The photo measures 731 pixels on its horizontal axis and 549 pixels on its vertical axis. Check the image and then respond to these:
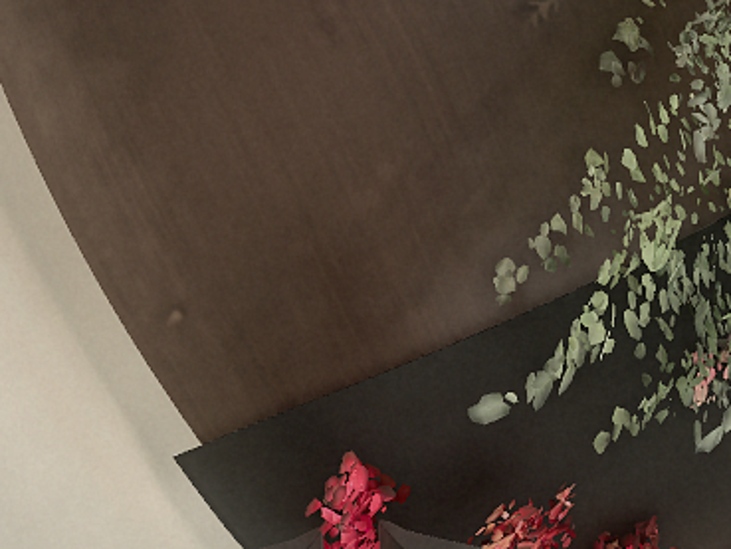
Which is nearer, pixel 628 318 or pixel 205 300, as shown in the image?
pixel 628 318

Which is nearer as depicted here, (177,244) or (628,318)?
(628,318)

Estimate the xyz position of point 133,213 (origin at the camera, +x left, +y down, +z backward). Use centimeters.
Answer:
(8.5, -2.3, -16.7)

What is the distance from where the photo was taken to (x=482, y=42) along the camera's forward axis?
154 mm

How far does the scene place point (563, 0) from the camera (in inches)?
5.87

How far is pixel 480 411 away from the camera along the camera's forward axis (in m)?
0.123

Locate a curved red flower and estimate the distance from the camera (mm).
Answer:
(359, 534), 163 mm

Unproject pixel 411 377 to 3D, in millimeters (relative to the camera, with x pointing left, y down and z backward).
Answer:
(-17, 39, -182)

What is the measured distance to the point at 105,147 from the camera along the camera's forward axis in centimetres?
16.0

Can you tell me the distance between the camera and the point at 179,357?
181mm

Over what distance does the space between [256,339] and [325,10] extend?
120mm

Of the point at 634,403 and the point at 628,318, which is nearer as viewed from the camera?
the point at 628,318

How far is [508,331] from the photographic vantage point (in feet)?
0.584

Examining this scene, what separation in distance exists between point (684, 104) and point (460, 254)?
110 millimetres

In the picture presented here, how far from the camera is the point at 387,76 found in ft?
0.514

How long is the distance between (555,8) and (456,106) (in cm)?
5.4

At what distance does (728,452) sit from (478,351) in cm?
16.2

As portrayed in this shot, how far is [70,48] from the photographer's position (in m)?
0.149
